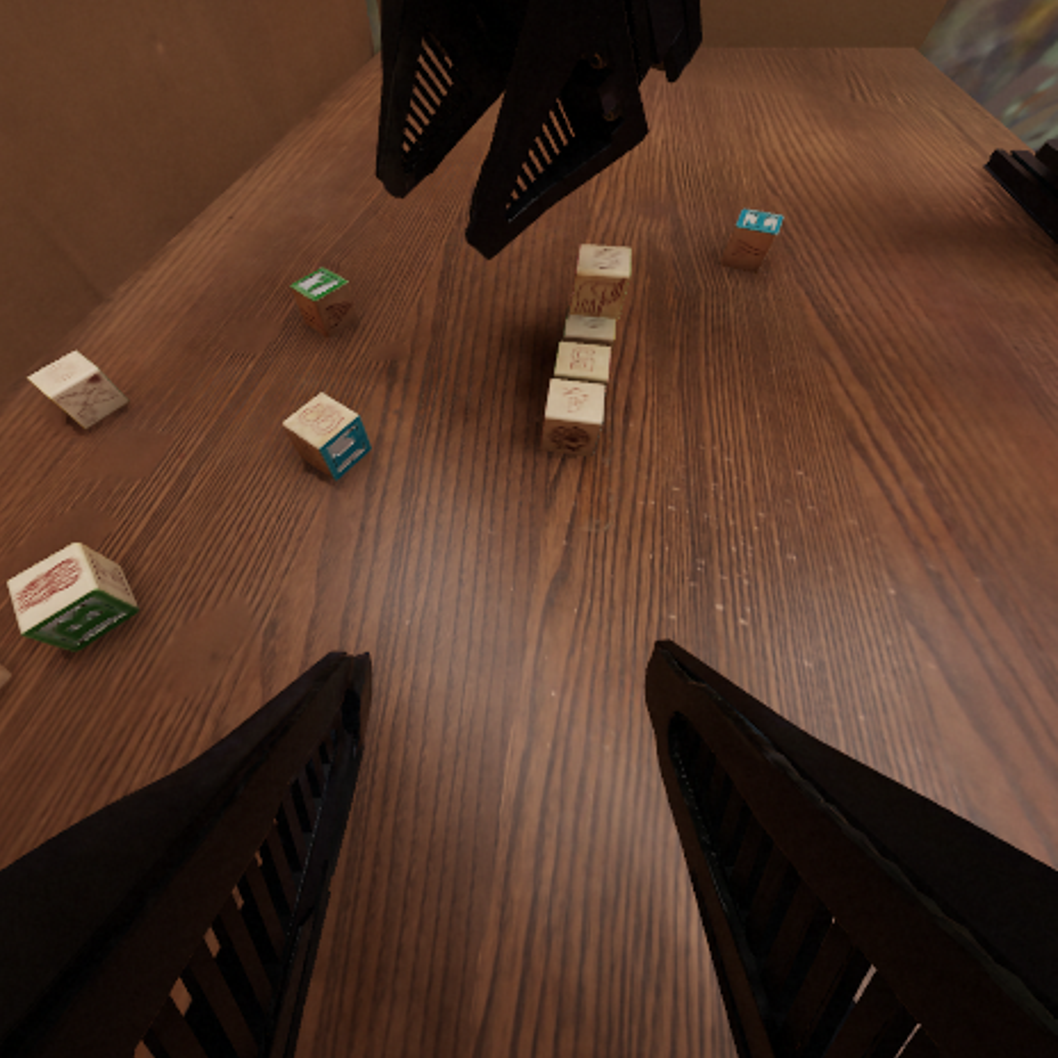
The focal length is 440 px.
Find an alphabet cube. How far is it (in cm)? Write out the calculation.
Location: (83, 593)
Opposite edges: (46, 558), (93, 640)
Apparent size = sqrt((93 - 46)^2 + (640 - 558)^2) = 95 px
Real size ≈ 4.2 cm
Distance = focal length * real size / apparent size = 440 * 4.2 / 95 = 19.5 cm
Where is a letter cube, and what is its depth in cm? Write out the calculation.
Location: (584, 365)
Opposite edges: (556, 360), (608, 369)
Apparent size = sqrt((608 - 556)^2 + (369 - 360)^2) = 53 px
Real size ≈ 3.0 cm
Distance = focal length * real size / apparent size = 440 * 3.0 / 53 = 24.9 cm
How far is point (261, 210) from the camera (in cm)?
43.8
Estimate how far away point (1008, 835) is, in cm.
15.5
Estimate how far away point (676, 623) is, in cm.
20.0
